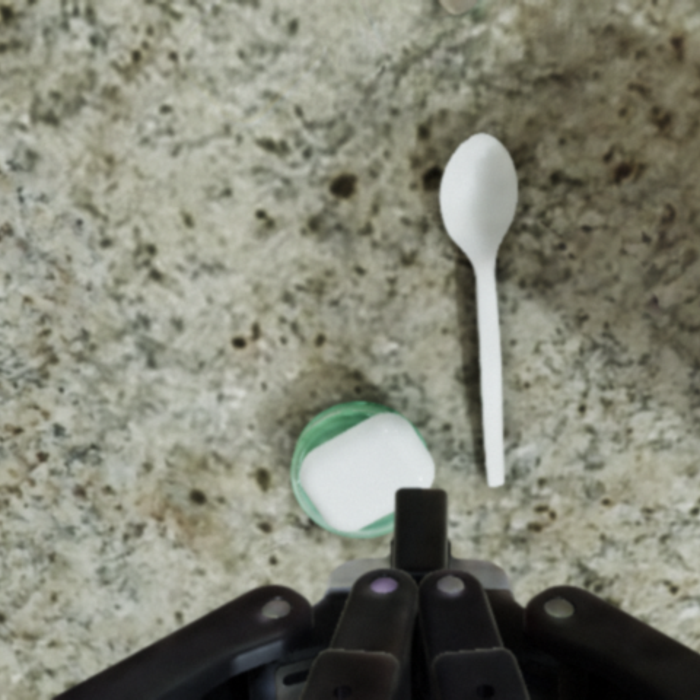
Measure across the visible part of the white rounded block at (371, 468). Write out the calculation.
True span: about 5.8 cm
Edges: (312, 502), (421, 441)
Span in the image = sqrt((421 - 312)^2 + (502 - 441)^2) = 125 px
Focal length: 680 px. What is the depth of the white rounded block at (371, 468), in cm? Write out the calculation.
Distance from the camera = focal length * true span / span in the image = 680 * 5.8 / 125 = 31.6 cm
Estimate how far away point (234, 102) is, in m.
0.310
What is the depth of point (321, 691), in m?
0.091
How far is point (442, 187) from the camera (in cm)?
30.2
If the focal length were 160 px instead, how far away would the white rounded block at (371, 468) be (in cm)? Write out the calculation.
Distance from the camera = focal length * true span / span in the image = 160 * 5.8 / 125 = 7.4 cm
